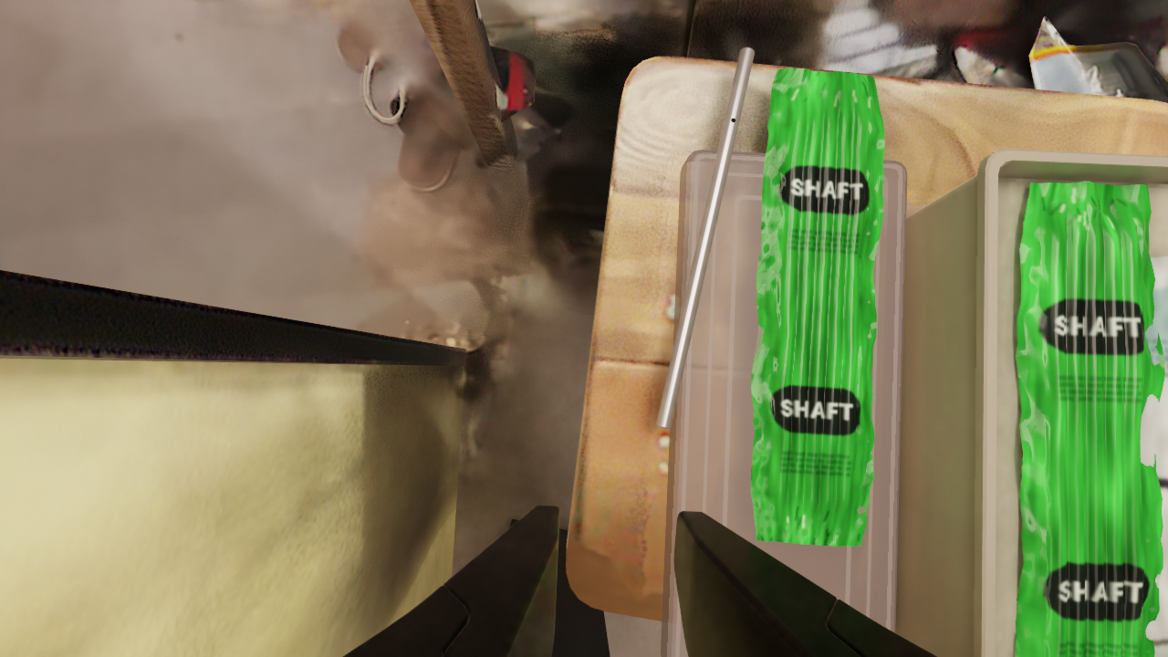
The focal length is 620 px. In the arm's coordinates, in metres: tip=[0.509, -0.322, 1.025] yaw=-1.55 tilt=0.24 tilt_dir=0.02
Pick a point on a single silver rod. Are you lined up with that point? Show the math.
Single silver rod: at (693, 292)
Going straight down, the gripper lands at: (572, 371)
Error right in the picture ≈ 0.054 m
Error up in the picture ≈ 0.066 m
Picture right, in the arm's axes = (cos(yaw), sin(yaw)) = (cos(-1.55), sin(-1.55)) = (0.021, -1.000)
Picture up, in the arm's axes = (-sin(yaw), cos(yaw)) = (1.000, 0.021)
Move = error right × picture right + error up × picture up = 0.054 × (0.021, -1.000) + 0.066 × (1.000, 0.021) = (0.067, -0.053) m
Goal = tip + move = (0.509, -0.322) + (0.067, -0.053) = (0.576, -0.375) m
Distance to move = √(0.067² + (-0.053)²) = 0.085 m
Lined up (within 0.02 m)? 0.085 ≥ 0.02, so no
